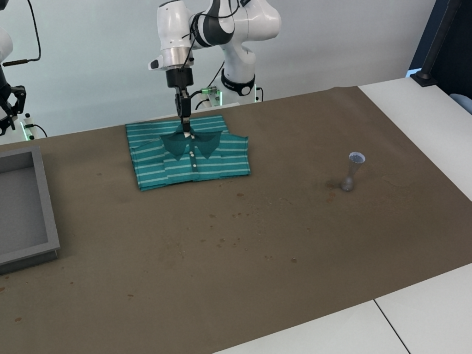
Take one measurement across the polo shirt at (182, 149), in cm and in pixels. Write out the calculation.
True size ~ 34.6 cm
Edges: (130, 157), (247, 140)
Size in the image = sqrt((247 - 130)**2 + (157 - 140)**2) = 118 px
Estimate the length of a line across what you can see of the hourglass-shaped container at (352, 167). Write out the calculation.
True size ~ 12.4 cm
Edges: (343, 190), (359, 152)
Size in the image = sqrt((359 - 343)**2 + (190 - 152)**2) = 41 px
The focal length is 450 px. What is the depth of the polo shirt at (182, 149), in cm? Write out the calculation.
Distance from the camera = focal length * true size / size in the image = 450 * 34.6 / 118 = 131.9 cm
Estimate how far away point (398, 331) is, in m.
1.020
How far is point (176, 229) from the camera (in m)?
1.170
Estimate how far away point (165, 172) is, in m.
1.285
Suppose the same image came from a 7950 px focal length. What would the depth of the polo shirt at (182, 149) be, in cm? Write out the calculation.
Distance from the camera = focal length * true size / size in the image = 7950 * 34.6 / 118 = 2331.1 cm
